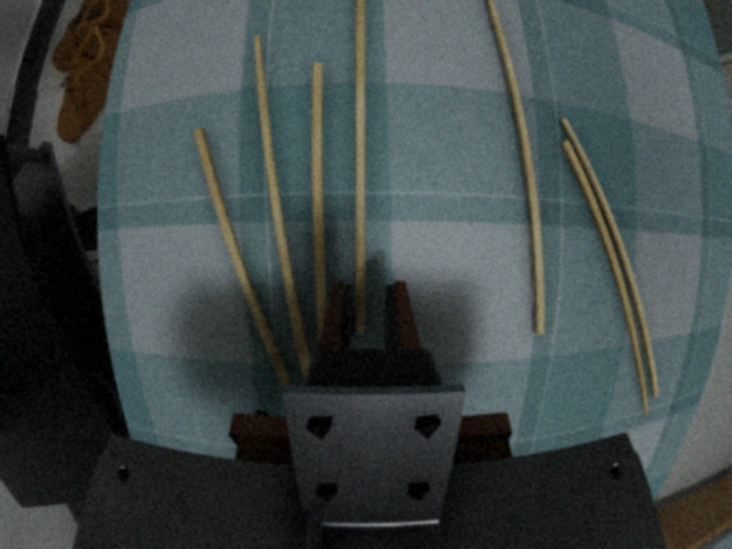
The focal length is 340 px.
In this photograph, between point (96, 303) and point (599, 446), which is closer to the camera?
point (599, 446)

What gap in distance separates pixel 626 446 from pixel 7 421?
0.665 metres

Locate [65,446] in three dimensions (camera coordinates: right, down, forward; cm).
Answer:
(-38.2, 21.9, 27.7)

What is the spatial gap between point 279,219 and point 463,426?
120mm

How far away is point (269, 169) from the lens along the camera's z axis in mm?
152

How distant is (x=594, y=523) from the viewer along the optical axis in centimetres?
5.1

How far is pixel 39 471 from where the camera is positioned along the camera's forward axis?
290 mm

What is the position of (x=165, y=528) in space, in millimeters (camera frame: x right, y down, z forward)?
(-45, 56, 52)

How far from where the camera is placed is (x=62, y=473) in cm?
28.7

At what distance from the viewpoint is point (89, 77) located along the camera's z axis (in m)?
0.451

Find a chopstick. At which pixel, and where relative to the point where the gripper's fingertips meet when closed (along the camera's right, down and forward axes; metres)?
(362, 283), offset (-0.003, -0.009, 0.023)

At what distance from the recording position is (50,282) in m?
0.335

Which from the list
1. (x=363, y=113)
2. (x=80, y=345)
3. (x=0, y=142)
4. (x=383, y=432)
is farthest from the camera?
(x=80, y=345)

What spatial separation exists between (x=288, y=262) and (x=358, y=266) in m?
0.033

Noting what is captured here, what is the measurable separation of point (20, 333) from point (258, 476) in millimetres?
425

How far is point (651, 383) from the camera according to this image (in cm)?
17.7

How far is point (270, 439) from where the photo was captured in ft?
0.252
